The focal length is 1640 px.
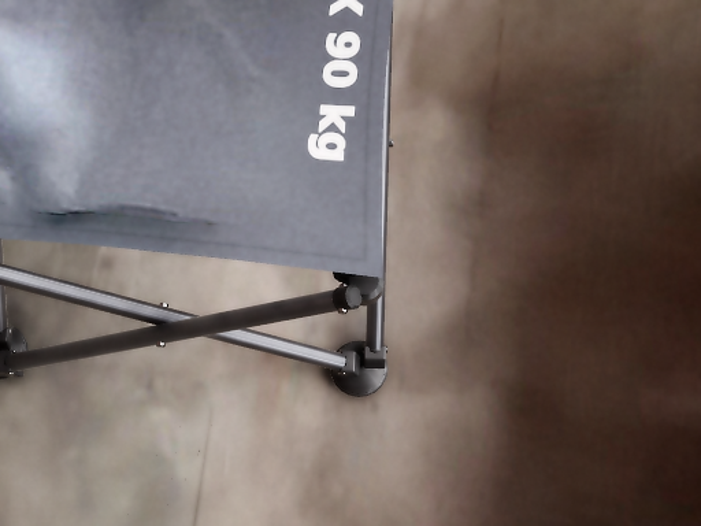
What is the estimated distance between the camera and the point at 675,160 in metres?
1.237

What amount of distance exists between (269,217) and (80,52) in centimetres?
16.2

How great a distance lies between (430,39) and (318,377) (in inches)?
11.07

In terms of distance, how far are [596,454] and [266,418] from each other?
237mm

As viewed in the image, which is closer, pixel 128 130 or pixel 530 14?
pixel 128 130

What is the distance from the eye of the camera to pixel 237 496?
115.9 centimetres

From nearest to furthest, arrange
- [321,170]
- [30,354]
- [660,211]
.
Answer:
[321,170] < [30,354] < [660,211]

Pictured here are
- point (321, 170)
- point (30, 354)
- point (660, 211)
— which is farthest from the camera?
point (660, 211)

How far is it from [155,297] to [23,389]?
0.115 m

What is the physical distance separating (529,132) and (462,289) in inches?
5.34

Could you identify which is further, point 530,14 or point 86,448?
point 530,14

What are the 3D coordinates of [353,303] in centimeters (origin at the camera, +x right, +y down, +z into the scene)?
(0.2, 2.4, 96.3)

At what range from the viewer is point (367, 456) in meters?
1.168

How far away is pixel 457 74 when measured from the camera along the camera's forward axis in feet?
4.123

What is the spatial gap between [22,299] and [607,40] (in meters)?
0.486

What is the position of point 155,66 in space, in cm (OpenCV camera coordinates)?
(-12.1, -12.2, 101.7)

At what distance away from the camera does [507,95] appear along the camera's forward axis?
125.2 cm

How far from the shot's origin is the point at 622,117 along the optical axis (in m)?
1.247

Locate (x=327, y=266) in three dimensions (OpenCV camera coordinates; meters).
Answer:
(-0.013, 0.002, 0.959)

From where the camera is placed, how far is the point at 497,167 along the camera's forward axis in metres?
1.234

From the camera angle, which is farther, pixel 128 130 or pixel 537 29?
pixel 537 29

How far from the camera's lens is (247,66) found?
101.5cm

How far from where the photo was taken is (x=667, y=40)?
126.7cm
